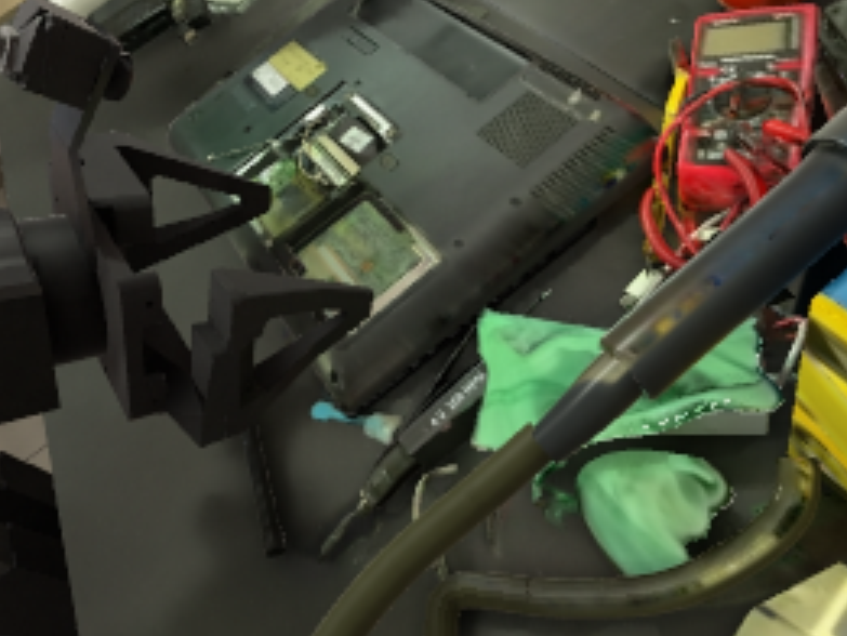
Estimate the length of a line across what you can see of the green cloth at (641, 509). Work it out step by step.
Actual span: about 6.8 cm
Edges: (584, 524), (733, 487)
Span in the image = sqrt((733 - 584)^2 + (524 - 487)^2) = 154 px
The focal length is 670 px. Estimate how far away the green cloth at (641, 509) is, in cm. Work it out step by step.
Distance from the camera = focal length * actual span / span in the image = 670 * 6.8 / 154 = 29.6 cm
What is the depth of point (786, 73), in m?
0.39
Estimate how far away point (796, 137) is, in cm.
34.8
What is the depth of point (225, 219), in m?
0.35
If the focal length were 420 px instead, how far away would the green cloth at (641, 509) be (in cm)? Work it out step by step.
Distance from the camera = focal length * actual span / span in the image = 420 * 6.8 / 154 = 18.5 cm
